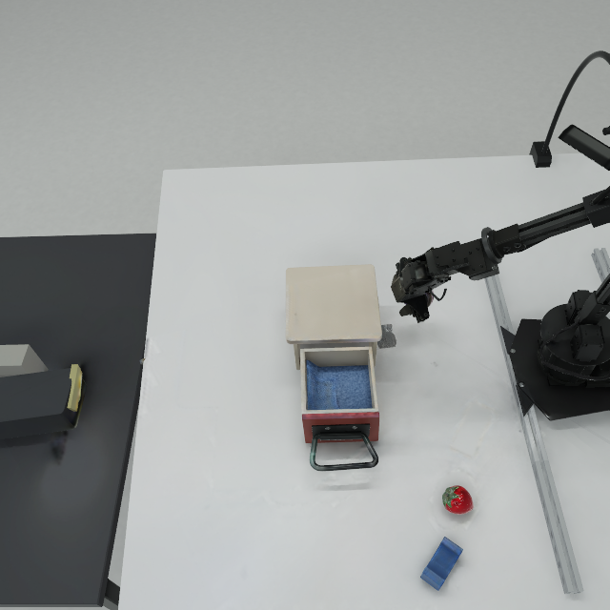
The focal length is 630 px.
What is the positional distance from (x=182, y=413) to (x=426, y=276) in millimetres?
457

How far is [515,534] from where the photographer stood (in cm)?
89.5

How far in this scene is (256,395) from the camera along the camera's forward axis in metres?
1.044

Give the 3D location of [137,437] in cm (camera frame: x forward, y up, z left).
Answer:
(101.1, -21.3, 27.0)

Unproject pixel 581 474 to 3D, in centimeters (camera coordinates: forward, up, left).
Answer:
(94.0, -25.4, -41.5)

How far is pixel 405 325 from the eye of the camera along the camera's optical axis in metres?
1.109

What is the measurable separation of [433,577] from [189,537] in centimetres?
35.0

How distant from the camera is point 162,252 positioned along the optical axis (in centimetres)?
123.6

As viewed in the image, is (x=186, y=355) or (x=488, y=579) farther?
(x=186, y=355)

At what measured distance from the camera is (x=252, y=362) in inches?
42.53

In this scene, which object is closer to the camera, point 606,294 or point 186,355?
point 606,294

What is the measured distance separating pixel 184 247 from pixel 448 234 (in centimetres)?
52.0

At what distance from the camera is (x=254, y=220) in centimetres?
127.2

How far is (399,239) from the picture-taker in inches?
48.19

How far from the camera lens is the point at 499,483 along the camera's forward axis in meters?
0.938

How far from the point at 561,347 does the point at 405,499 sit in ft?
1.075

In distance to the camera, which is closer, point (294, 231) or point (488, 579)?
point (488, 579)
